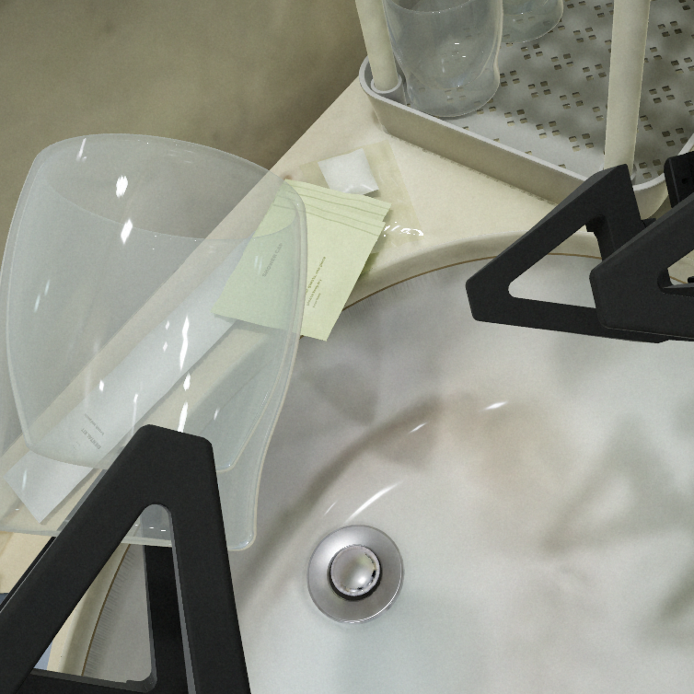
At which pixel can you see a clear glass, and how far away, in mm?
(143, 296), 174 mm

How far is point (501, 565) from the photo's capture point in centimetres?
54.9

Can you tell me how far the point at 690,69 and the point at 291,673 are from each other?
0.45 m

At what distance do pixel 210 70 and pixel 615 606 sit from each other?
15.18 inches

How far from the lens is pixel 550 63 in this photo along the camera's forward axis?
552mm

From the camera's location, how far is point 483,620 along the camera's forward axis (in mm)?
534

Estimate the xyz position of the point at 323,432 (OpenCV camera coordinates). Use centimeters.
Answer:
(-1.6, 5.7, 57.7)

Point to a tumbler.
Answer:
[451,66]

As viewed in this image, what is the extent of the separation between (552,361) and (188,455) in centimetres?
42.6

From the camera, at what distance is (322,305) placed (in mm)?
481

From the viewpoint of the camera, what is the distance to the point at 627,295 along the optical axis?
210 mm

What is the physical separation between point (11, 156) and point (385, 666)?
0.36 meters

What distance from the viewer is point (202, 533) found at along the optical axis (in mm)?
168

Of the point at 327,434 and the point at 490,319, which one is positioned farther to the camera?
the point at 327,434

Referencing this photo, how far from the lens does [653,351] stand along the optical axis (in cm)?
52.4

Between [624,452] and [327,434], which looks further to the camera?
[327,434]

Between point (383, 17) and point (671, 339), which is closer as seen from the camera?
point (671, 339)

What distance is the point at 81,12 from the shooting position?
399 mm

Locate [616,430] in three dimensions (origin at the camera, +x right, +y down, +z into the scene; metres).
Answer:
(0.171, 0.053, 0.546)
